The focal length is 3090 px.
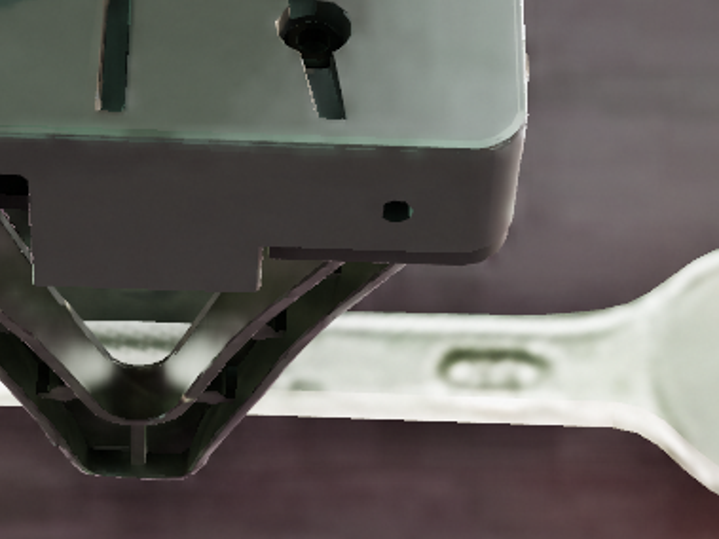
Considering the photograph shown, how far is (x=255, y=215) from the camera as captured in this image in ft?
0.789

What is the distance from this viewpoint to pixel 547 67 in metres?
0.402

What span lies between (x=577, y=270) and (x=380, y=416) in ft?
0.167

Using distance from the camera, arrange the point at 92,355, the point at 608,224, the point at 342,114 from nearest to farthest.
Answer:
1. the point at 342,114
2. the point at 92,355
3. the point at 608,224

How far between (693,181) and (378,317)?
0.213 ft

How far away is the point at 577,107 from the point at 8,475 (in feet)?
0.302

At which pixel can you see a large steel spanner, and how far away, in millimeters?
(691, 367), 340 millimeters

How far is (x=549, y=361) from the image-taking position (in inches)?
13.39

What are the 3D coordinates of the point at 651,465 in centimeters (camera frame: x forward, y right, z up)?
(36.4, 3.4, -2.3)

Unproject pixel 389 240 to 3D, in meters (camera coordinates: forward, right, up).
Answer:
(0.243, 0.002, 0.002)

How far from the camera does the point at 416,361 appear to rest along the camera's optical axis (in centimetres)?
33.9

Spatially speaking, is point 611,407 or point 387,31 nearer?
point 387,31

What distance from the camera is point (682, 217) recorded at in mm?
388

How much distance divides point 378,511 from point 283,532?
1.1cm

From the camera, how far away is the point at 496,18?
24.3cm

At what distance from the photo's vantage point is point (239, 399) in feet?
1.055

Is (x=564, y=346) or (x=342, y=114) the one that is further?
(x=564, y=346)

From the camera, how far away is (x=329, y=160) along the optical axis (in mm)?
235
